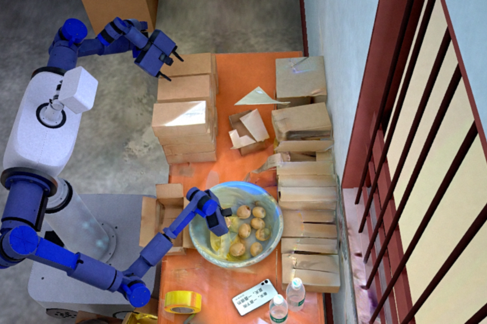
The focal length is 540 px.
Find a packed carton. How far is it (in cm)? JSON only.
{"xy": [162, 121], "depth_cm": 201.5}
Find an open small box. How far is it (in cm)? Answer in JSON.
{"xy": [249, 122], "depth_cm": 222.8}
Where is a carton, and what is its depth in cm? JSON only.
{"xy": [297, 125], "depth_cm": 201.6}
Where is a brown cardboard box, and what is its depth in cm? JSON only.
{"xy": [299, 90], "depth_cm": 216.7}
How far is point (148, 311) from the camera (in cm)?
209.2
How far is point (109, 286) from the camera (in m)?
1.555
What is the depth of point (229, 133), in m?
2.215
